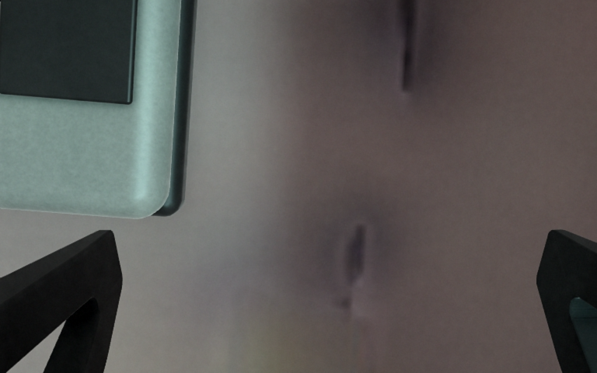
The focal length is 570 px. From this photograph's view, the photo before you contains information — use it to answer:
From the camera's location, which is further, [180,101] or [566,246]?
[180,101]

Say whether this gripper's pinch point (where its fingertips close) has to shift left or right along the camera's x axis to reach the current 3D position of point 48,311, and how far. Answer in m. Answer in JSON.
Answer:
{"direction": "left", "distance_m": 0.045}

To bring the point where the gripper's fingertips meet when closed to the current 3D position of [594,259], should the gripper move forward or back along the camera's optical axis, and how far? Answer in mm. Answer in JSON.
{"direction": "back", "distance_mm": 22}

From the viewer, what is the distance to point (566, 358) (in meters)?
0.11

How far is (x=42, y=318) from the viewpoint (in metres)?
0.09

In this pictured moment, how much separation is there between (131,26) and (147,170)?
0.16 metres

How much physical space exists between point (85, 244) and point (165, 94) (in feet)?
1.94

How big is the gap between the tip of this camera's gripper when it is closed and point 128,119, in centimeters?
57.8

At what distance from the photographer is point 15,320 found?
0.08 metres

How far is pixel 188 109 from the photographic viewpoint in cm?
76.9

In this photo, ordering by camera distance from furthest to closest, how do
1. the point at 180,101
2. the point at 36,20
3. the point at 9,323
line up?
the point at 180,101
the point at 36,20
the point at 9,323

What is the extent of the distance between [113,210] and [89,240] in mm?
596

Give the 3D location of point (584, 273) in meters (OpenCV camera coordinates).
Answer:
(0.051, 0.016, 0.103)

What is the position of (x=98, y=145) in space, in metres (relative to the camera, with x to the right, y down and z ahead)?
(-0.229, -0.047, 0.658)

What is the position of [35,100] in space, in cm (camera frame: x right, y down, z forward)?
(-29.8, -9.7, 65.1)

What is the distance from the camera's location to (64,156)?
2.160 ft

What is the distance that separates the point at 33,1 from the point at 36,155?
169mm

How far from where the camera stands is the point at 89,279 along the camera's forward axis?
104mm

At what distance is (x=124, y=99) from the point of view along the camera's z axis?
2.121ft

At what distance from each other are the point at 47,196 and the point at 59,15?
8.07 inches

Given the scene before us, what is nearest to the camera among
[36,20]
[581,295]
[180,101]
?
[581,295]

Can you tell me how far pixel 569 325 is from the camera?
10.9cm

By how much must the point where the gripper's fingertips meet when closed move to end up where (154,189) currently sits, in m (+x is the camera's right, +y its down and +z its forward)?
(-0.177, -0.011, 0.557)

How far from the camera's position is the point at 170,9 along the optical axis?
664mm

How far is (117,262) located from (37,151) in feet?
1.97

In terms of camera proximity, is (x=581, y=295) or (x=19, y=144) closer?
(x=581, y=295)

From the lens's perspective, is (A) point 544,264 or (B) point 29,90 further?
(B) point 29,90
